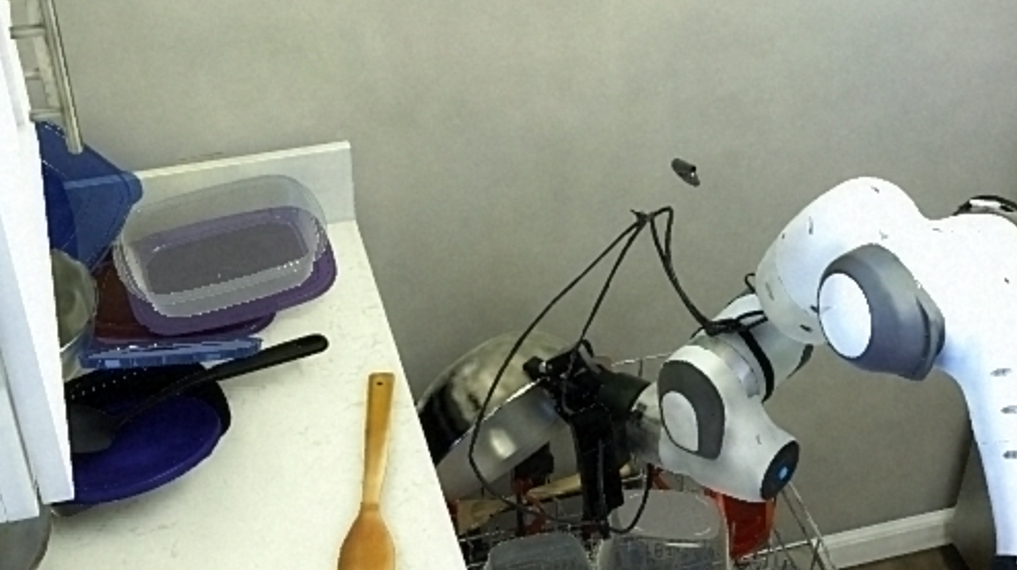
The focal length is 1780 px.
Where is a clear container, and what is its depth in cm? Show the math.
Position in the image: (165, 245)
Opposite edges: (119, 273), (325, 217)
Span in pixels = √((325 − 119)² + (273 − 217)²) = 213 px
Physical span ≈ 22.5 cm
Depth = focal length × physical span ÷ span in pixels = 1780 × 22.5 ÷ 213 = 188.0 cm
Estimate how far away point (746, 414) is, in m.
1.768
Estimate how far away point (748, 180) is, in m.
2.277
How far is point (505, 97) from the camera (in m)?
2.061
